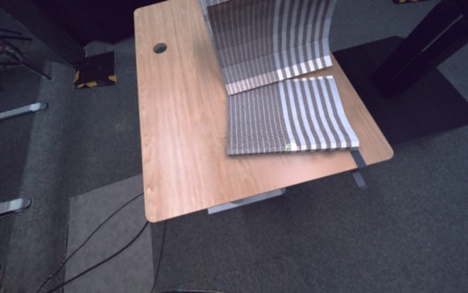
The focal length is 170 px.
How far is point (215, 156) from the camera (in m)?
0.434
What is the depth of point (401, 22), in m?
1.354
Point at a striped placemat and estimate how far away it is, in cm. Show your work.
Location: (309, 105)
Endpoints: (227, 119), (344, 112)
Span in pixels = sqrt((344 - 227)^2 + (119 - 112)^2) = 117 px
Real span ≈ 30.3 cm
Depth = focal length * real span / span in pixels = 170 * 30.3 / 117 = 44.0 cm
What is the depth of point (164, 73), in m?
0.545
